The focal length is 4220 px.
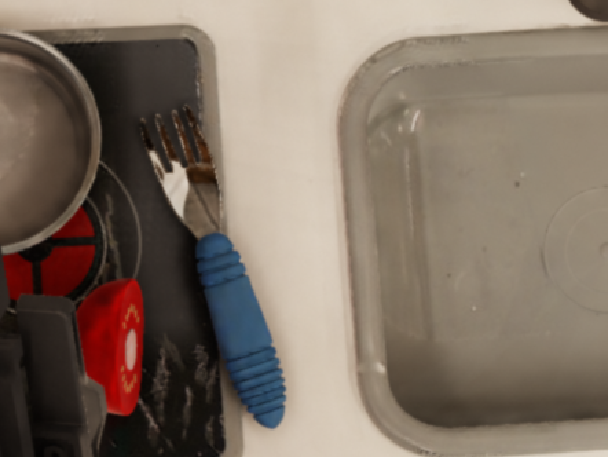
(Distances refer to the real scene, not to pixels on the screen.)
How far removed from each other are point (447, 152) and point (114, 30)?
0.170m

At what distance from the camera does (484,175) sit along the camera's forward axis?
1.887 meters

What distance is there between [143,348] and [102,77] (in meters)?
0.118

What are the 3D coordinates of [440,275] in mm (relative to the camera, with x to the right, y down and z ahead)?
(61, 21, 1879)

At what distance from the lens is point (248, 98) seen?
5.971ft

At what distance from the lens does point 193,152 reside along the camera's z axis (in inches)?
71.27

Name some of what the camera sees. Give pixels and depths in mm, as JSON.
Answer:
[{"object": "silver metal pot", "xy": [22, 112], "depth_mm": 1807}, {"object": "blue handled utensil", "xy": [253, 346], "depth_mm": 1787}]

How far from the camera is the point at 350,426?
1.802 meters

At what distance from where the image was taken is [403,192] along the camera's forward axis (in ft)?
6.180

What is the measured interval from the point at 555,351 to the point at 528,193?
0.237 ft

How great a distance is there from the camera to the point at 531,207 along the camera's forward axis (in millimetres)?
1887

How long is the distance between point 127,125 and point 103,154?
0.016 m

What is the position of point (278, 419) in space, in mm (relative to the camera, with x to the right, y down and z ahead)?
(-11, 81, 1790)

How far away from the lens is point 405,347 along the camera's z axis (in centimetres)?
187.3

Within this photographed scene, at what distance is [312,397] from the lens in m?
1.802
